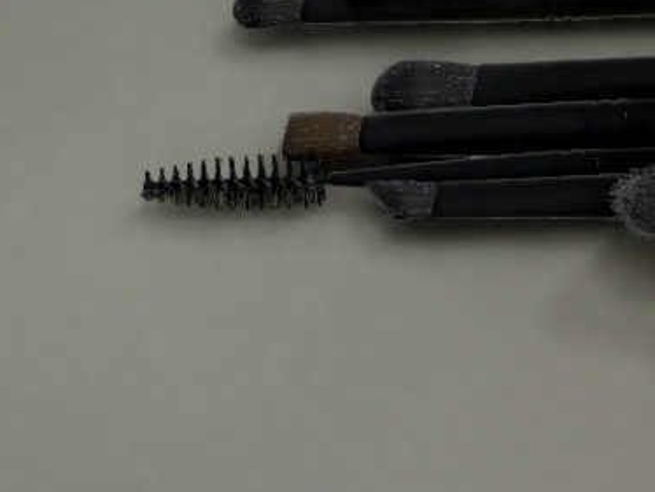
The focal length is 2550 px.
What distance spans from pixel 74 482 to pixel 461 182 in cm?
6.3

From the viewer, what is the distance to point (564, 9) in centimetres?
35.3

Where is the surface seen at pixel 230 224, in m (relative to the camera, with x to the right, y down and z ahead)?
(-0.013, -0.003, 0.336)

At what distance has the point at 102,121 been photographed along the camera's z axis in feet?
1.171

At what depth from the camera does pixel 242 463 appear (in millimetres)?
303

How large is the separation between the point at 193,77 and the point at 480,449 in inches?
3.44

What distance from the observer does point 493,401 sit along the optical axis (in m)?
0.303

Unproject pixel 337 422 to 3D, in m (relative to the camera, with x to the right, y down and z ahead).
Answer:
(0.001, 0.021, 0.305)

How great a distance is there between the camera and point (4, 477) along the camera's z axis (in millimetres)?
308

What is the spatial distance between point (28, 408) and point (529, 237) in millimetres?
66

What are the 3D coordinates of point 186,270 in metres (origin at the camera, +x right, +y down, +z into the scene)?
(-0.018, 0.003, 0.330)

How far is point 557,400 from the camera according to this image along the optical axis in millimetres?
302

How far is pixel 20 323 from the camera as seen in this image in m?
0.328

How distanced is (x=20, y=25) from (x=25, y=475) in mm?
93

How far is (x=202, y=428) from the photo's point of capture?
30.8 centimetres

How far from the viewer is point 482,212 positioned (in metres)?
0.323
